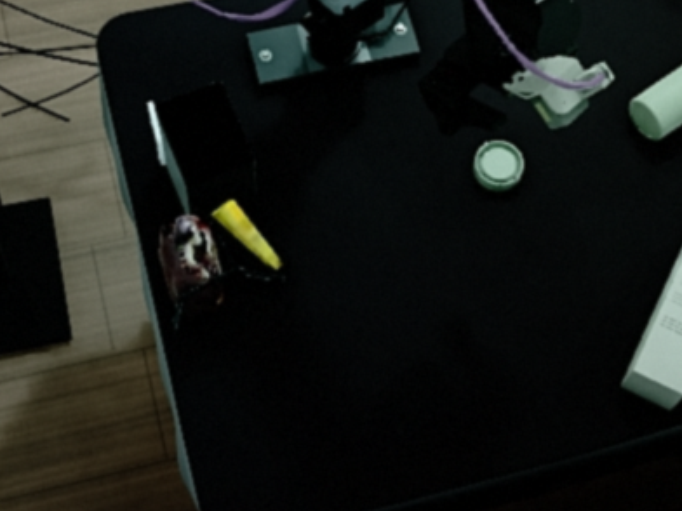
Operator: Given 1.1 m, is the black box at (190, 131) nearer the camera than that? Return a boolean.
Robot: false
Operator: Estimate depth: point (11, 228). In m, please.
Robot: 2.47 m
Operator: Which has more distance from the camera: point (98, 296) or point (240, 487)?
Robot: point (98, 296)
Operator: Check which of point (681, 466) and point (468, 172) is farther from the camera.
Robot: point (681, 466)
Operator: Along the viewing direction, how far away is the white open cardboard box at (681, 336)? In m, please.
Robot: 1.61 m
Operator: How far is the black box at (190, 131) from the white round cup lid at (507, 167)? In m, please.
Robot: 0.40 m
